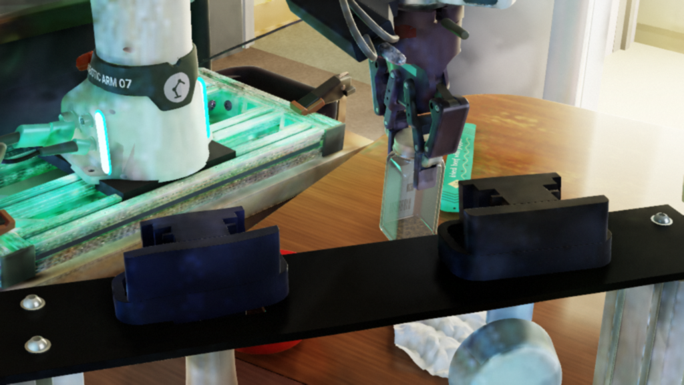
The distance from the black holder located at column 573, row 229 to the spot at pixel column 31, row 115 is 93 centimetres.
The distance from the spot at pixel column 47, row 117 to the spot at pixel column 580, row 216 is 94 centimetres.
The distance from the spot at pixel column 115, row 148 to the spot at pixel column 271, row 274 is 71 centimetres.
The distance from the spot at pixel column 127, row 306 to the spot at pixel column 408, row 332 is 49 centimetres.
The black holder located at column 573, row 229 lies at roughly 62 centimetres from the camera.
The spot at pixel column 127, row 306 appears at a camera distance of 57 centimetres.
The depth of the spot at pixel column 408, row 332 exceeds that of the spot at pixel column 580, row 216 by 40 centimetres.
